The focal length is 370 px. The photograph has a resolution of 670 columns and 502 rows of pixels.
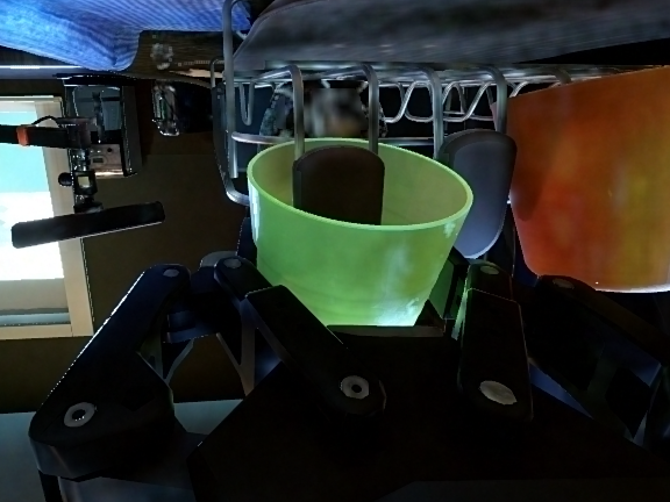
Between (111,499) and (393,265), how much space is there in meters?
0.083

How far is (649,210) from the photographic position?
0.529 ft

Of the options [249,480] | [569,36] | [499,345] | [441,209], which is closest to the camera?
[249,480]

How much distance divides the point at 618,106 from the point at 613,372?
0.094 metres

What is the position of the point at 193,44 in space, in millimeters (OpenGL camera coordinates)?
(-182, 264, -412)

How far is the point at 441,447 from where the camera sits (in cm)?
7.8

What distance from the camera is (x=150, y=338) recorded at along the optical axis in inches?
3.40

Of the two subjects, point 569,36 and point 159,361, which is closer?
point 159,361

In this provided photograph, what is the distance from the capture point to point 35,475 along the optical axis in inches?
56.72

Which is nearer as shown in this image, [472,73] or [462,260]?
[462,260]

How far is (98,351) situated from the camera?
0.251 ft

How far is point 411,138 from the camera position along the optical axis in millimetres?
194

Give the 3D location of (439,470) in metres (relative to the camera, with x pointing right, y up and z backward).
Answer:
(0.015, -0.035, -0.074)

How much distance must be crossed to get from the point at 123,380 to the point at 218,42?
445 mm

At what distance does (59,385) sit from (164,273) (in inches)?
1.69

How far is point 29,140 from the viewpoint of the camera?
0.393 m

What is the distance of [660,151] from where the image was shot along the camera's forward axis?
0.153 metres
